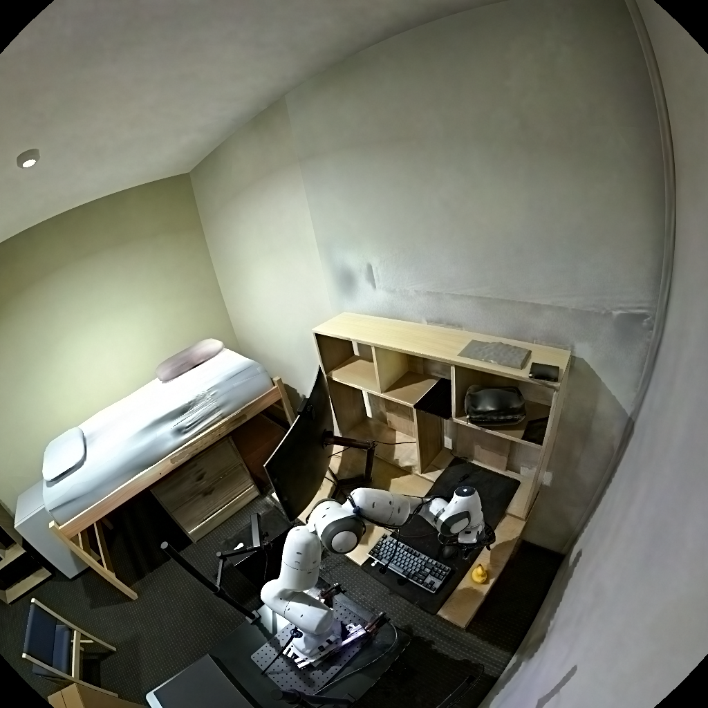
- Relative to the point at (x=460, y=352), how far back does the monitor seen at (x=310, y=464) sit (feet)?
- 0.6 feet.
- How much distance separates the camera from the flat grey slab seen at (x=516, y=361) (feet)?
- 3.3 feet.
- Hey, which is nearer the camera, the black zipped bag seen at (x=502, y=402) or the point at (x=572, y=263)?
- The point at (x=572, y=263).
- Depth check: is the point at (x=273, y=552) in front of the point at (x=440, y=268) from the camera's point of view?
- No.
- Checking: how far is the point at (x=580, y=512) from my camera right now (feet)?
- 4.2 feet.
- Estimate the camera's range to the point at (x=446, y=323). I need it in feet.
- 4.7 feet.
